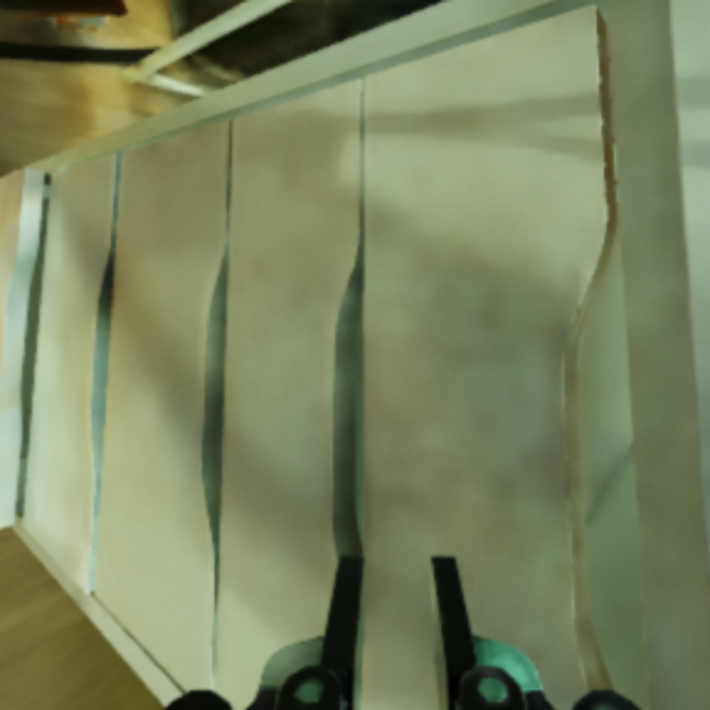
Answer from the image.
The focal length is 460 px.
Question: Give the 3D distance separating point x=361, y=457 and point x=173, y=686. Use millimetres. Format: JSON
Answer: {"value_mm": 152}

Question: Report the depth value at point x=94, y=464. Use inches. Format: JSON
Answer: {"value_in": 15.7}

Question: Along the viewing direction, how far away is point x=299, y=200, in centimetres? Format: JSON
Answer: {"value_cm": 22.0}

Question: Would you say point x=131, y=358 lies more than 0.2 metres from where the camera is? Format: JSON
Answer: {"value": true}

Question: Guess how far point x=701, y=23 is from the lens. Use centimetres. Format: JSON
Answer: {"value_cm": 9.0}

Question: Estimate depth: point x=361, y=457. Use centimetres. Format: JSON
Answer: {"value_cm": 36.5}

